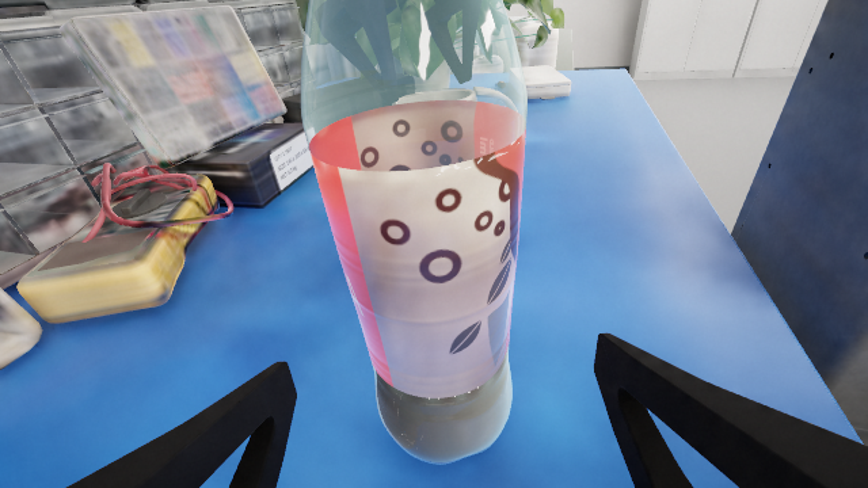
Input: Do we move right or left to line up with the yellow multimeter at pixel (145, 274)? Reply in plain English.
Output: Compared with the jaws, the yellow multimeter at pixel (145, 274) is off to the left.
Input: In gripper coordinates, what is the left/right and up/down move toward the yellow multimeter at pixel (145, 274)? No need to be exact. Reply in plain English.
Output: The alignment correction needed for the yellow multimeter at pixel (145, 274) in the gripper's frame is 8 in to the left and 2 in down.
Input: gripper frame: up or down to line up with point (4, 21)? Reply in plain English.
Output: For pointing at point (4, 21), the required vertical shift in the end effector's frame is up.
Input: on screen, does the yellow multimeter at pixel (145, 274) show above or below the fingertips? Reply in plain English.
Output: In the picture, the yellow multimeter at pixel (145, 274) is above the fingertips.
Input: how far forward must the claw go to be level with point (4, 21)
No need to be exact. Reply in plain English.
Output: Measured along the approach axis, the fingertips are short of point (4, 21) by 10 in.
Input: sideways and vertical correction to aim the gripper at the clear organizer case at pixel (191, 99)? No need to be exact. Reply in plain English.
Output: The gripper is lined up with the clear organizer case at pixel (191, 99) once it moves 10 in to the left and 2 in up.
